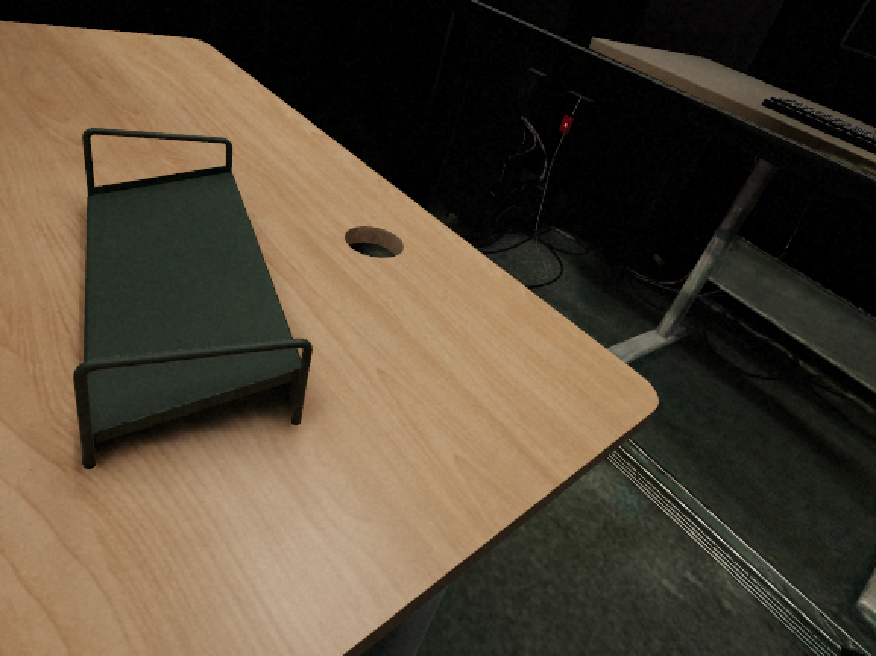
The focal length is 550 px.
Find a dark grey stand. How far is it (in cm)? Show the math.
Location: (178, 319)
Edge pixels: (85, 297), (280, 305)
Size in pixels = sqrt((280 - 85)**2 + (305 - 297)**2) = 195 px
True size ~ 10.7 cm
Depth = focal length * true size / size in pixels = 550 * 10.7 / 195 = 30.2 cm
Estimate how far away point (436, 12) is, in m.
1.778
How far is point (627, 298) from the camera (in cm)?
187.6
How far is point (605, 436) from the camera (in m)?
0.347
